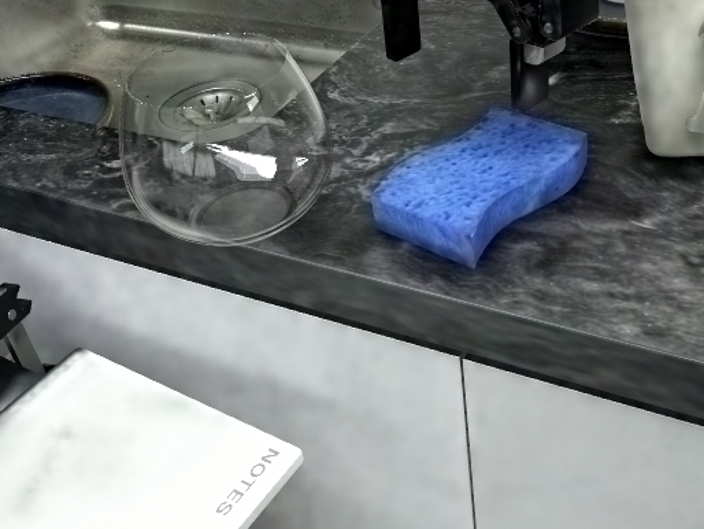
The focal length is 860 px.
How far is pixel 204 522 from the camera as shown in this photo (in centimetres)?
49.6

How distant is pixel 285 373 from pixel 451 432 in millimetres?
119

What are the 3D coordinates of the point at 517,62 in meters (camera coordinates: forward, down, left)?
(0.409, -0.097, -0.079)

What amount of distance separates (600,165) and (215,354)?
286 mm

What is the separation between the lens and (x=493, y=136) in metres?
0.511

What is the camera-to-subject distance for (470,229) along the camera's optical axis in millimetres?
444

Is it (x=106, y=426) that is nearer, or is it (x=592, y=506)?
(x=592, y=506)

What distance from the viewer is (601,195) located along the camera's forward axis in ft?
1.614

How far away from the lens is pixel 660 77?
0.471 meters

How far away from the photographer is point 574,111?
1.865ft

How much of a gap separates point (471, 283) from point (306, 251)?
99mm

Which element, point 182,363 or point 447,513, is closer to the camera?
point 447,513

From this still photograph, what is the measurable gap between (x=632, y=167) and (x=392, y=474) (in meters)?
0.254

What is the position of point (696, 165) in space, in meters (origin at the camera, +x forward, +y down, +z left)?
(0.502, -0.059, -0.204)

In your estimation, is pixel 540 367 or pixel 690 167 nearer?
pixel 540 367

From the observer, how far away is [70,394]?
59.4 cm

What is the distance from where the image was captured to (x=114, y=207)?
1.810 feet
